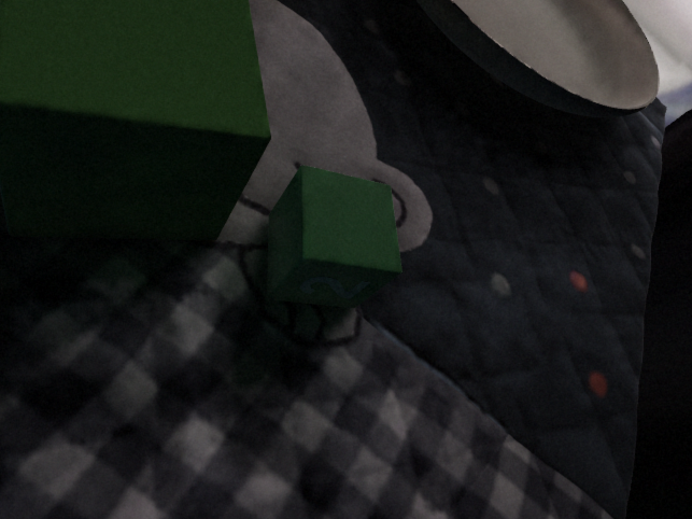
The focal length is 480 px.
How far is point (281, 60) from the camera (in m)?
0.19
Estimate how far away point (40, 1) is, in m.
0.09
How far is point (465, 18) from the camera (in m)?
0.22
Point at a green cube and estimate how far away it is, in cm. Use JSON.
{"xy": [149, 97], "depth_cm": 9.4}
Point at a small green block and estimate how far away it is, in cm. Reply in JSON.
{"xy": [307, 249], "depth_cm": 11.9}
